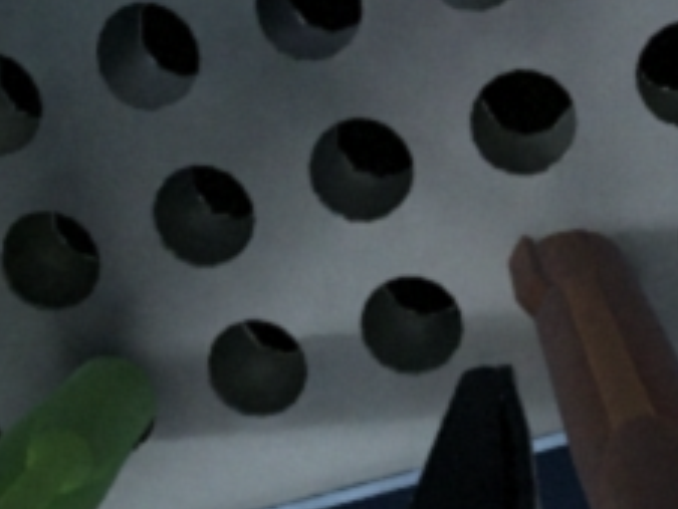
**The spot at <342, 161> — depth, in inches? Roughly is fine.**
Approximately 8 in.

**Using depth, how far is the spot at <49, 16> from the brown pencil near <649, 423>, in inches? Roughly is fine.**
Approximately 3 in.

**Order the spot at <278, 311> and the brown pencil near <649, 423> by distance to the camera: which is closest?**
The brown pencil near <649, 423>.

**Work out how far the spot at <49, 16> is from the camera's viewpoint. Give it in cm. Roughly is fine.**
Approximately 18 cm.

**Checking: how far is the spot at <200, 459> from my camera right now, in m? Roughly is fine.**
Approximately 0.19 m.

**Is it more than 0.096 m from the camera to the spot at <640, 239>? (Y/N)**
Y.

